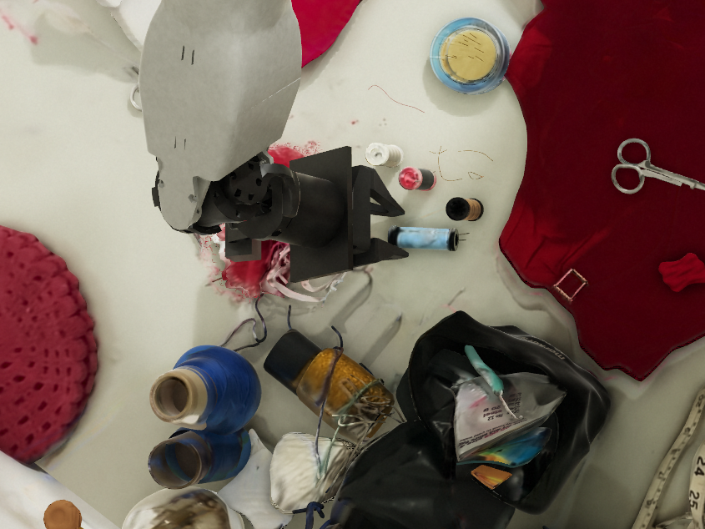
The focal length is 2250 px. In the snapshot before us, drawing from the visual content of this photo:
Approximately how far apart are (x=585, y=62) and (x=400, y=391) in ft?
1.019

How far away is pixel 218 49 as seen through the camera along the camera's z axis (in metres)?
1.610

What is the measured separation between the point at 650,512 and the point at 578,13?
1.358 feet

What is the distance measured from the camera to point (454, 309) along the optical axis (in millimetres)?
1893

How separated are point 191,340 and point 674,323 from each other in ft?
1.384

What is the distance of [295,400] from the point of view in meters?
1.931

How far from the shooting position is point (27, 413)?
197.8 cm

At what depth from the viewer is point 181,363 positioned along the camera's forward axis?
6.036ft

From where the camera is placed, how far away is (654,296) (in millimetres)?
1831

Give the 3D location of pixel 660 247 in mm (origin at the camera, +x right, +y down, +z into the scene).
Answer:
(251, -14, 1833)

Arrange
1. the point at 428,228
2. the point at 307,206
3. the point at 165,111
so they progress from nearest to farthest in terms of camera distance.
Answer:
the point at 165,111
the point at 307,206
the point at 428,228

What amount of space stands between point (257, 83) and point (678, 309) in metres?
0.421

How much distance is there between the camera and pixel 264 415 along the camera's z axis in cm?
193.9

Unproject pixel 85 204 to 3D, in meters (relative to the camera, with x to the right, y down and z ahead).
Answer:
(-0.235, -0.052, 1.979)

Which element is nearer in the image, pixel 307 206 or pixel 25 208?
pixel 307 206

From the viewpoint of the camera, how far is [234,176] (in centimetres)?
171.4

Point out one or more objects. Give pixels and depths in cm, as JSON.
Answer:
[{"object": "white elastic ribbon", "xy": [285, 292], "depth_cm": 191.9}, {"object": "round blue pin container", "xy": [470, 68], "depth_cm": 186.0}, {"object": "small light blue thread spool", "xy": [450, 238], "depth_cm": 187.3}, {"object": "red garment", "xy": [694, 12], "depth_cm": 181.8}]

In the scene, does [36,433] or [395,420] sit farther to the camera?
[36,433]
